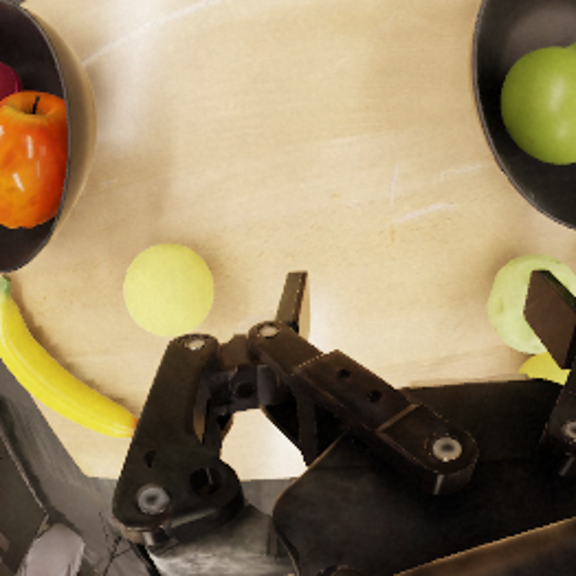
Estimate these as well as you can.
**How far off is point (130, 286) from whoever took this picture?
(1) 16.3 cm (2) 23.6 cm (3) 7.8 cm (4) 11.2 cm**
2

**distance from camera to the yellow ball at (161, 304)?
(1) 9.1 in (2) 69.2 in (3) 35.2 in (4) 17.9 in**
1

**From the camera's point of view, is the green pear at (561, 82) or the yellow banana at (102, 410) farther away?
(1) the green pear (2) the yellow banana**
2

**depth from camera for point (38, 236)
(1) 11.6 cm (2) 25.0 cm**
2

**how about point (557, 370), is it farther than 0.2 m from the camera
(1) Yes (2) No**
1

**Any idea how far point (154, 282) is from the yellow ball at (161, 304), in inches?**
0.5 in

